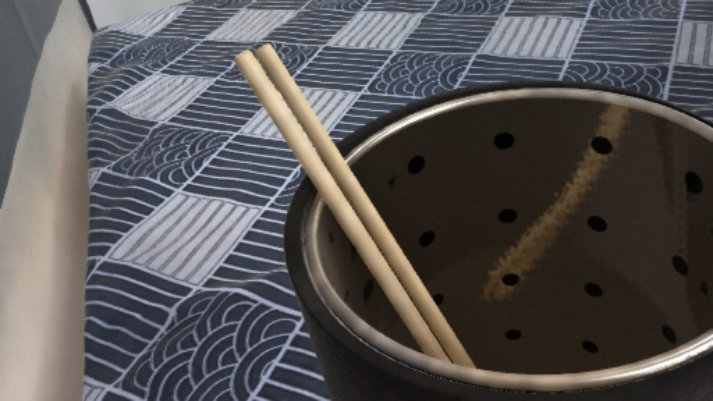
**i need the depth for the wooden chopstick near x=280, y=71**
6.1 inches

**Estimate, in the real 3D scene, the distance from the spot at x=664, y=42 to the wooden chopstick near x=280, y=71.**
18.1 inches

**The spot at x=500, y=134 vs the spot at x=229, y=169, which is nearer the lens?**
the spot at x=500, y=134

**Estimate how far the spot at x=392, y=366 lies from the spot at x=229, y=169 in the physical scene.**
15.1 inches

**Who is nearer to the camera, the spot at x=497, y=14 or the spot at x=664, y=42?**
the spot at x=664, y=42

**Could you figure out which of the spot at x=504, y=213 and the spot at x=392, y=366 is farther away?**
the spot at x=504, y=213

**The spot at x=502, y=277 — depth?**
9.0 inches

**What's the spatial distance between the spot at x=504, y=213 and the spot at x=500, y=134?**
1.2 inches

